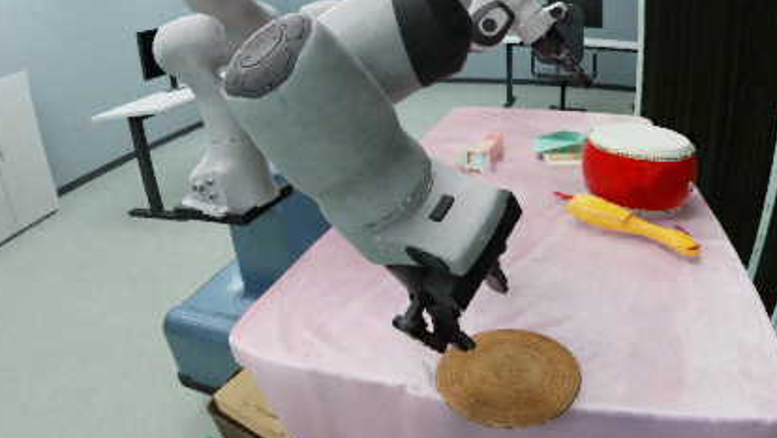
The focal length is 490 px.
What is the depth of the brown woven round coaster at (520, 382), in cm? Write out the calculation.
Actual size ≈ 15.5 cm
Edges: (435, 378), (581, 378)
Apparent size = 581 − 435 = 146 px
Depth = focal length × actual size ÷ apparent size = 490 × 15.5 ÷ 146 = 52.0 cm
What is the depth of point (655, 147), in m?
0.764
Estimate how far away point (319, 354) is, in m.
0.555
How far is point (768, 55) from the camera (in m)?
1.305
